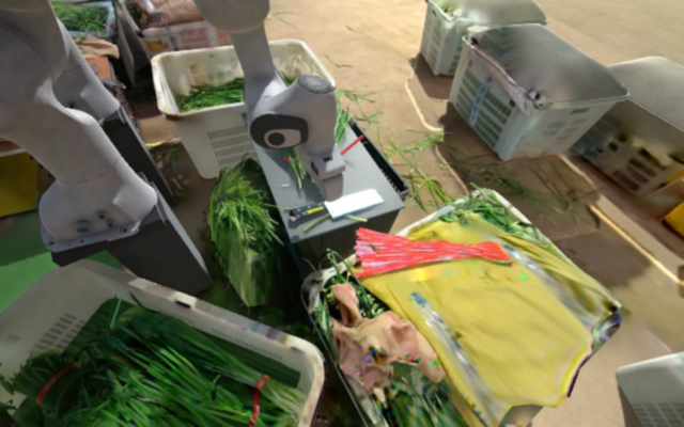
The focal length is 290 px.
How much distance separates the camera from the spot at pixel (62, 50) (cm)?
~44.6 cm
Tell me the distance from the viewpoint to the yellow sack seen at (515, 332). Answer in cm.
~58.9 cm
Next: the spot at pixel (251, 37) or the spot at pixel (87, 388), which is closer to the camera?
the spot at pixel (251, 37)
Which has the lower depth value, the spot at pixel (293, 77) or the spot at pixel (72, 265)?
the spot at pixel (72, 265)
Which of the spot at pixel (141, 5) and the spot at pixel (315, 169) is the camera farther from?
the spot at pixel (141, 5)
Now find how far the spot at pixel (72, 265) is from the yellow sack seen at (515, 332). Answer in cm.
~97.8 cm
